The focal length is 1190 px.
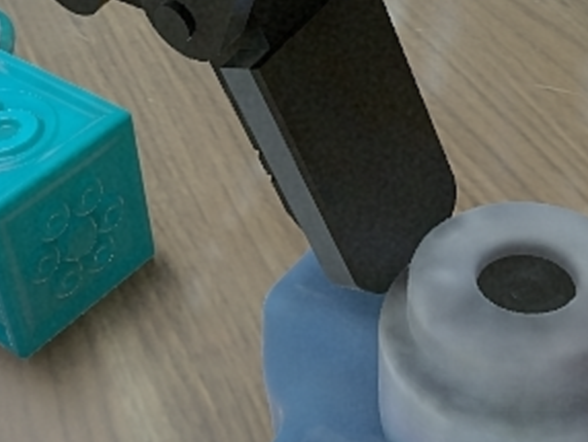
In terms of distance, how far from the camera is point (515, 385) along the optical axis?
136mm

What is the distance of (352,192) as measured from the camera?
14.9cm

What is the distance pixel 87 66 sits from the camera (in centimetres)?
43.6

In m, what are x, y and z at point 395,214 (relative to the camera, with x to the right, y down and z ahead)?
(0.013, -0.001, 0.155)

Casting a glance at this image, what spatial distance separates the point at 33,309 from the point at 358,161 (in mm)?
194

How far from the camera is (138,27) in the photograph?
0.45 m

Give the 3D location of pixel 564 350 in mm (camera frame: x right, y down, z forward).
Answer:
(30, 15, 134)

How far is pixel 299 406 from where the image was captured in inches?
6.42

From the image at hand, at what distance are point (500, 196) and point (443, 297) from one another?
236 mm

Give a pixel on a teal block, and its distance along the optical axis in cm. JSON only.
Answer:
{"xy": [48, 239], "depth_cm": 31.6}

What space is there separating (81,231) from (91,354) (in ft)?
0.12

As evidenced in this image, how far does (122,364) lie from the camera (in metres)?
0.33

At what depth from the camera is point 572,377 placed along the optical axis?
13.5 centimetres

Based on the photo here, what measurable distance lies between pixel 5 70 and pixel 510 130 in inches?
6.46

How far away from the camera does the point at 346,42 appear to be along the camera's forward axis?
0.14 metres
